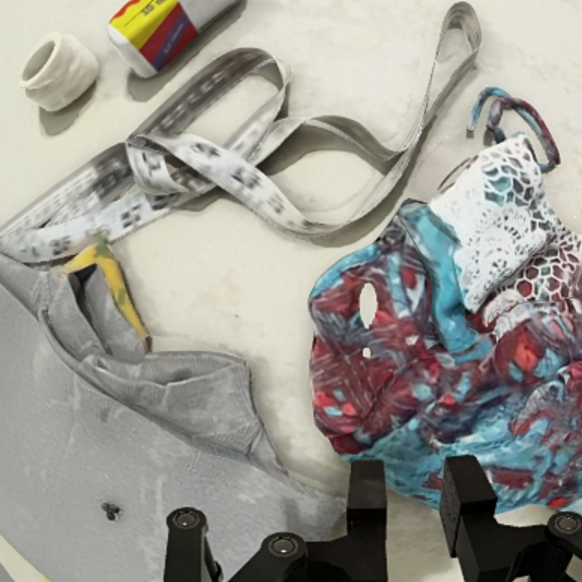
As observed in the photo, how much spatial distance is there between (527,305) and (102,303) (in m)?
0.224

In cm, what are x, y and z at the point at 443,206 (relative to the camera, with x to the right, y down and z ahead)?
(6.8, -3.7, 16.1)

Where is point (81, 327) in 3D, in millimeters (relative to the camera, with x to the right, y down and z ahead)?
(-113, 24, 191)

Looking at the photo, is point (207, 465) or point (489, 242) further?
point (207, 465)

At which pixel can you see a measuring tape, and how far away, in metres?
[132,161], 0.184 metres

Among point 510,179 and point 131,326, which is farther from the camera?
point 131,326

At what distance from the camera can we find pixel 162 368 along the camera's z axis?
186mm

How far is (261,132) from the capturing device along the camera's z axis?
188mm

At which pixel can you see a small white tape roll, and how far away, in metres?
(57,77), 0.189 metres

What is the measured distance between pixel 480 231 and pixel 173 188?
151 mm

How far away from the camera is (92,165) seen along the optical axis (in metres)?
0.205

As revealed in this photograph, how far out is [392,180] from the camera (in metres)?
0.177

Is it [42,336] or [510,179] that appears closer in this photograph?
[510,179]

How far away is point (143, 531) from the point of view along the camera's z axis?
0.201 metres

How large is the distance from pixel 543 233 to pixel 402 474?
140 mm

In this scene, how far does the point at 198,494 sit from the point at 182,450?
0.031m

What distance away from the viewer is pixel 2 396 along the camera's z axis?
211 millimetres

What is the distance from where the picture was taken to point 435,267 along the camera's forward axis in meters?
0.167

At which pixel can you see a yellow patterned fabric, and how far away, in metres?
[105, 266], 0.199 metres

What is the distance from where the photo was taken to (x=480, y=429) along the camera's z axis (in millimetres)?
166
